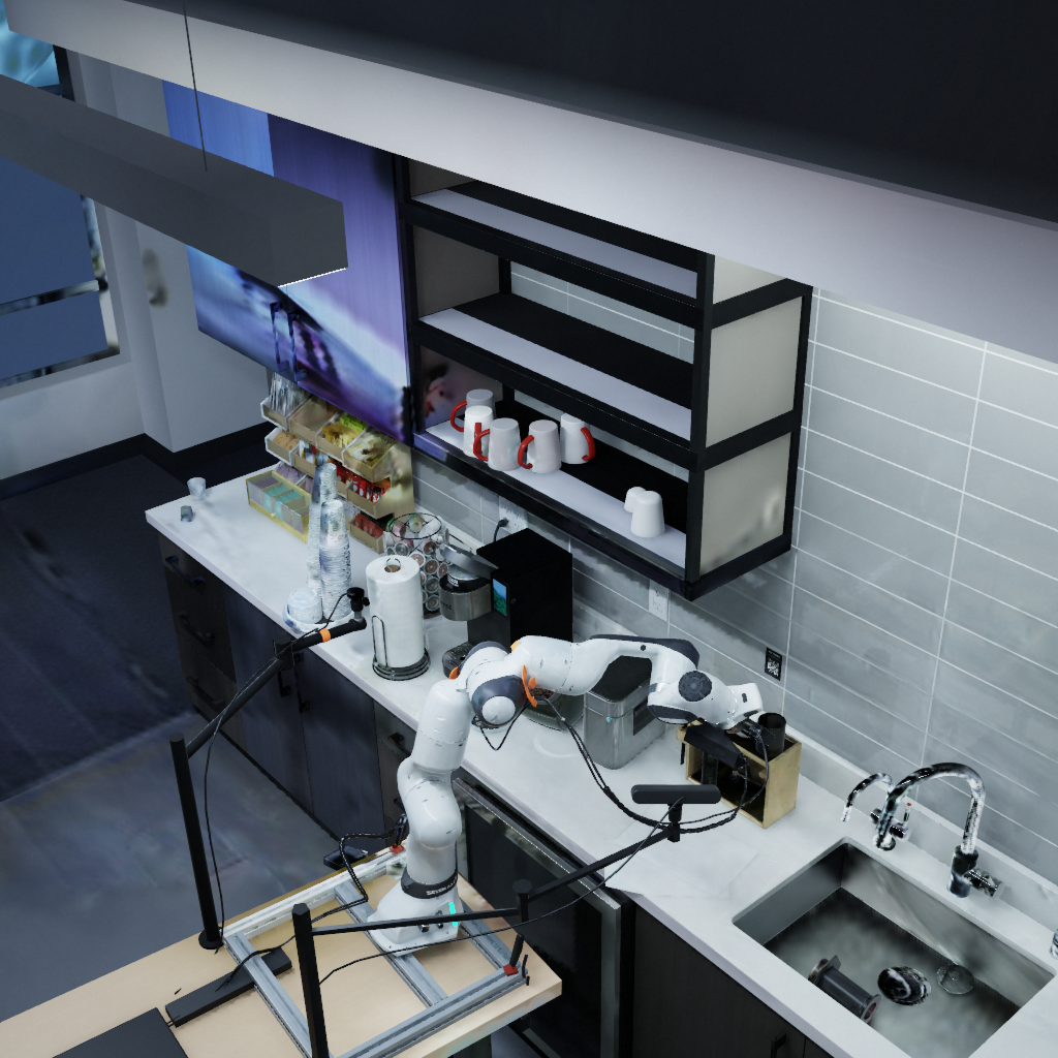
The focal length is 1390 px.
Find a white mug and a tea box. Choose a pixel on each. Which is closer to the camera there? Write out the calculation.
White mug: at (541, 450), depth: about 349.0 cm
Tea box: at (283, 502), depth: about 456.6 cm
Comparison: 349.0 < 456.6
Closer: white mug
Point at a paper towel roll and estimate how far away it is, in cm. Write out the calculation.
Location: (395, 608)
Opposite edges: (370, 614), (422, 608)
Size in pixels = sqrt((422 - 370)^2 + (614 - 608)^2) = 52 px
Physical size: about 14.3 cm
Depth = focal length * physical size / size in pixels = 1390 * 14.3 / 52 = 382.2 cm
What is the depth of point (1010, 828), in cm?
302.9
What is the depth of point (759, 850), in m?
3.243
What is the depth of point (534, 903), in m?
3.446
